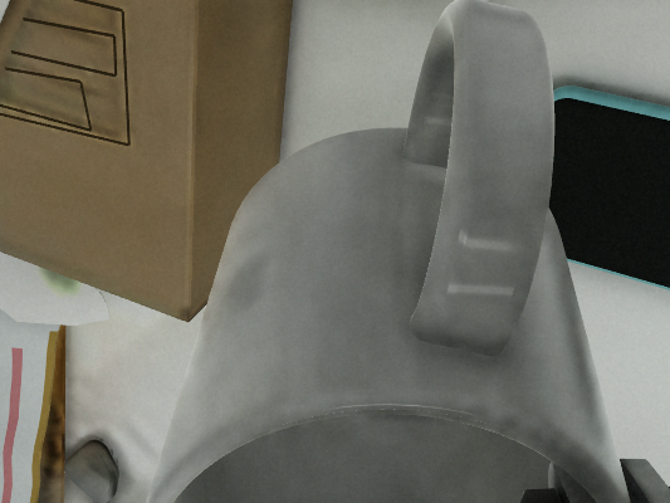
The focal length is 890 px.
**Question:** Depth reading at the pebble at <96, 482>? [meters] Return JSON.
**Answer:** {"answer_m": 0.567}

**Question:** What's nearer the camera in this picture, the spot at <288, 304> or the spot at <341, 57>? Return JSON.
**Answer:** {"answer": "spot at <288, 304>"}

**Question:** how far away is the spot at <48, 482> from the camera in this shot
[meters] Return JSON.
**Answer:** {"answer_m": 0.592}

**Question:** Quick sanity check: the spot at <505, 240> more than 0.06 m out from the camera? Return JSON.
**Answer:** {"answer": true}

